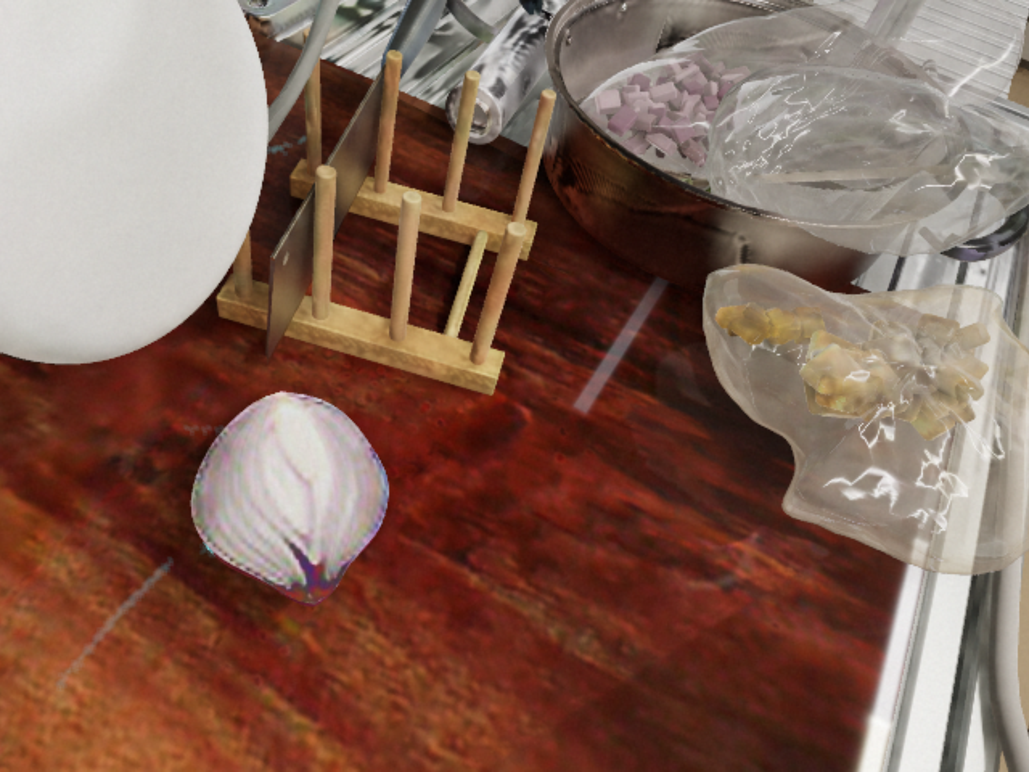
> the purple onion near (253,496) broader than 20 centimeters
No.
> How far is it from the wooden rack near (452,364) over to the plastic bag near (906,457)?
About 21.5 centimeters.
